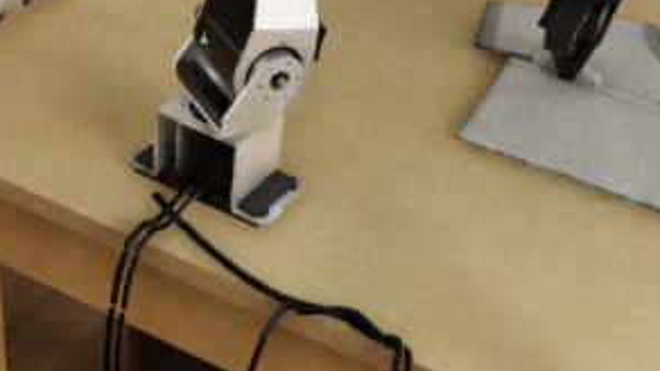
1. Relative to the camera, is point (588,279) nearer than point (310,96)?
Yes.
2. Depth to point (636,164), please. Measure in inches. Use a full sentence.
Point (636,164) lies at roughly 37.3 inches from the camera.
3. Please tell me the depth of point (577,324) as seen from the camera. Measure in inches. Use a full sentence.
The distance from the camera to point (577,324) is 32.0 inches.
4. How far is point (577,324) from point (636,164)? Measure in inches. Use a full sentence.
The estimated distance from point (636,164) to point (577,324) is 7.3 inches.
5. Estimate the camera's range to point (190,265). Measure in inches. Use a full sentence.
From the viewpoint of this photo, point (190,265) is 32.3 inches away.
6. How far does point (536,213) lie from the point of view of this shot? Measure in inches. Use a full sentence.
The distance between the lens and point (536,213) is 35.5 inches.
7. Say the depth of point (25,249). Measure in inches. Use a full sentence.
In this image, the depth of point (25,249) is roughly 36.6 inches.
